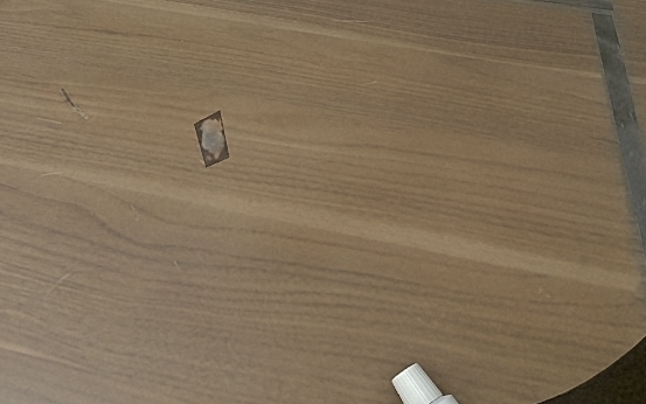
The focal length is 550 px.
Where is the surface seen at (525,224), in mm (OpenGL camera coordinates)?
(118, -12, -334)

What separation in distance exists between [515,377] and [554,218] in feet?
0.339

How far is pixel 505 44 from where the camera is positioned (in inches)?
16.86

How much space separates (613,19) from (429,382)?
1.170 feet

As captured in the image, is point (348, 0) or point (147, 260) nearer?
point (147, 260)

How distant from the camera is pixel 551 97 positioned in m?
0.397

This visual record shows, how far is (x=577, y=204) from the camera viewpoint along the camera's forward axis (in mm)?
345

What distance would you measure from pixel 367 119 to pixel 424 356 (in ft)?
0.532

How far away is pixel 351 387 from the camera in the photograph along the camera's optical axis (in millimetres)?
274

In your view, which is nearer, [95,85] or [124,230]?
[124,230]

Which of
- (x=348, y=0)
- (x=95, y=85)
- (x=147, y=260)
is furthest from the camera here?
(x=348, y=0)

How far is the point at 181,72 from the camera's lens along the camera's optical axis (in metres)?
0.391

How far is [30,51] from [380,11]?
0.275 m

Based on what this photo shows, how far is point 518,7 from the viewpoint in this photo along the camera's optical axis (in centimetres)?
45.7

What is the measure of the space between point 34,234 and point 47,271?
0.027 meters

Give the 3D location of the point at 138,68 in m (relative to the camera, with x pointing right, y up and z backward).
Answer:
(-0.137, 0.099, -0.391)

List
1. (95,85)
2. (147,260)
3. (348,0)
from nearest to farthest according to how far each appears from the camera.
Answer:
(147,260) < (95,85) < (348,0)

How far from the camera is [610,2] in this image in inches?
18.38

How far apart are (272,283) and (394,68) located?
195 mm

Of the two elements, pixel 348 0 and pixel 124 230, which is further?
pixel 348 0

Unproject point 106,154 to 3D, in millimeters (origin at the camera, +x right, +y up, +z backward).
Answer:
(-140, 31, -344)

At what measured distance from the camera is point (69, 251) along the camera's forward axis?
11.95 inches

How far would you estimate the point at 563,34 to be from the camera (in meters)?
0.439
